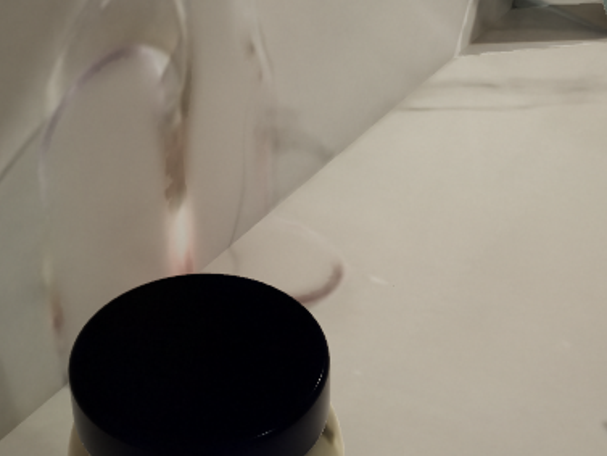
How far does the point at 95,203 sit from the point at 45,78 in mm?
67

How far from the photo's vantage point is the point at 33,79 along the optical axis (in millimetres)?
387

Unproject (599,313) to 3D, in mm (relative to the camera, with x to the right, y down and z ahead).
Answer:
(133, 38, 505)

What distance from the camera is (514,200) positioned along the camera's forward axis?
578 mm

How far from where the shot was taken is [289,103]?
548 mm

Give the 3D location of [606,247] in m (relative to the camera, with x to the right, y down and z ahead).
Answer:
(0.146, 0.009, 0.546)

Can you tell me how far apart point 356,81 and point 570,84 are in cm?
15.2

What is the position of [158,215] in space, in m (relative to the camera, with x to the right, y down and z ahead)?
(-0.064, -0.006, 0.482)

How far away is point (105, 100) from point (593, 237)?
0.259m

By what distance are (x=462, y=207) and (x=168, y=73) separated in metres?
0.190

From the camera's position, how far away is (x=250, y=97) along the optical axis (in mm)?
515

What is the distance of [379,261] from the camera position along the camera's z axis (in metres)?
0.535

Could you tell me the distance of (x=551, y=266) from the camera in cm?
53.3

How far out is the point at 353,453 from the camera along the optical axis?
0.435 m

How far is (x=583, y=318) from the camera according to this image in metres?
0.503

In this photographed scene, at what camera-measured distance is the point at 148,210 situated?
18.69 inches
